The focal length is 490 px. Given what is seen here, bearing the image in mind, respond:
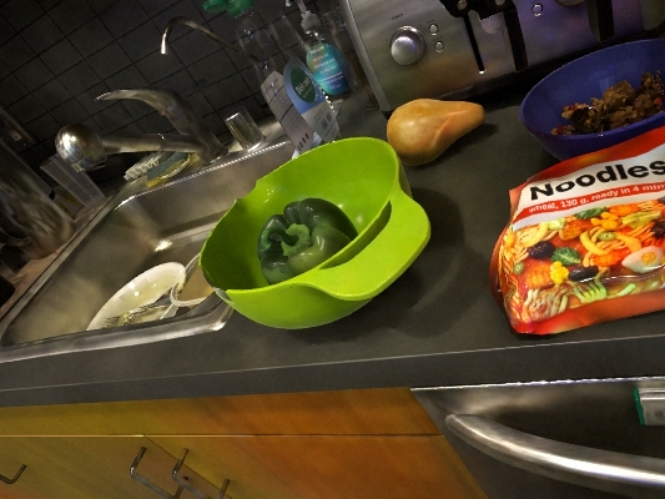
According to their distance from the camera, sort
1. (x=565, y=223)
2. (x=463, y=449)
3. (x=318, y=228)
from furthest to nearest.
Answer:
(x=463, y=449) → (x=318, y=228) → (x=565, y=223)

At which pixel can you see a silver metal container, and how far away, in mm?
(45, 227), 949 mm

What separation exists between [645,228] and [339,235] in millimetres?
204

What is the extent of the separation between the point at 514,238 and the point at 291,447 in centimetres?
39.4

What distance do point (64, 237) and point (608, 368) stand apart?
0.975 metres

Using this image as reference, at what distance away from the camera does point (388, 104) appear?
0.570 metres

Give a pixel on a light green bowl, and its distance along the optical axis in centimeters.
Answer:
(233, 261), 45.5 centimeters

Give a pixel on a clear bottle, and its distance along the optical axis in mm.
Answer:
(256,31), 551 mm

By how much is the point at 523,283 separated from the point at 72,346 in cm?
55.5

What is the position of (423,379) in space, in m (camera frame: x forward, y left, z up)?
(0.363, -0.069, -0.098)

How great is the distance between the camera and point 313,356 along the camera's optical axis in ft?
1.303

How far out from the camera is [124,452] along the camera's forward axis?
0.770m

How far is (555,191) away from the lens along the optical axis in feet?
1.072

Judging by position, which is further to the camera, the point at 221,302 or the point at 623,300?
the point at 221,302

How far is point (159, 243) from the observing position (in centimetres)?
105.1

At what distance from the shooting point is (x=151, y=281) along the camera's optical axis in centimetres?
92.2

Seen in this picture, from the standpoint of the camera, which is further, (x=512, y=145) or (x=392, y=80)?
(x=392, y=80)

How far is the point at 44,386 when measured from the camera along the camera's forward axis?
1.939 feet

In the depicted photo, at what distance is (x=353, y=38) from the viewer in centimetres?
54.1

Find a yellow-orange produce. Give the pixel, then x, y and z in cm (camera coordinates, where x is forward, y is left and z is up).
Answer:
(412,129), at (49.3, -8.2, 12.3)

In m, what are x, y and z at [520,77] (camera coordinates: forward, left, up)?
(0.492, -0.194, 0.177)
